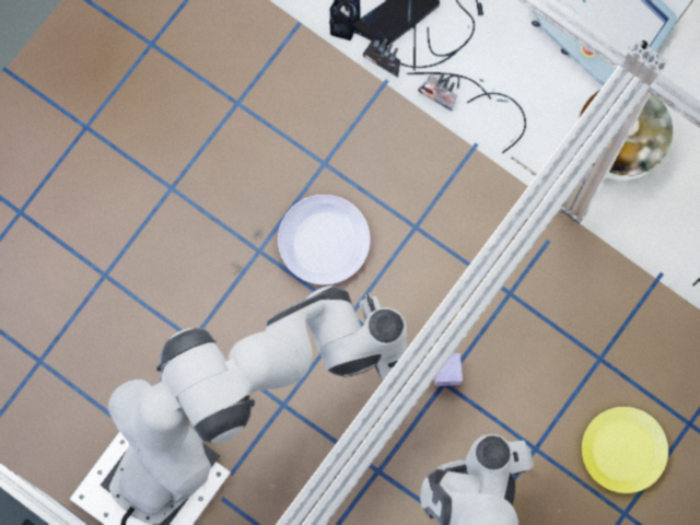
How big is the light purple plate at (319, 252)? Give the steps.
Physical size ≈ 20.2 cm
Opposite edges: (277, 239), (369, 239)
Apparent size = 369 - 277 = 92 px
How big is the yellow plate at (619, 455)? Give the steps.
Physical size ≈ 18.7 cm
Opposite edges: (625, 406), (625, 493)
Apparent size = 493 - 406 = 87 px
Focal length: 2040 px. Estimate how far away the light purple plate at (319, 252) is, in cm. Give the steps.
Distance from the camera = focal length · physical size / apparent size = 2040 · 20.2 / 92 = 447.9 cm
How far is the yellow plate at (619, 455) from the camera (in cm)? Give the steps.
Distance from the camera = focal length · physical size / apparent size = 2040 · 18.7 / 87 = 438.5 cm
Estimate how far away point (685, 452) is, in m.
4.413
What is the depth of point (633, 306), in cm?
447.8
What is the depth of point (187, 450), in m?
3.999
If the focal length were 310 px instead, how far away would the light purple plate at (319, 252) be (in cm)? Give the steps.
Distance from the camera = focal length · physical size / apparent size = 310 · 20.2 / 92 = 68.1 cm
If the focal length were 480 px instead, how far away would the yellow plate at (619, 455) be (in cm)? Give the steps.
Distance from the camera = focal length · physical size / apparent size = 480 · 18.7 / 87 = 103.2 cm
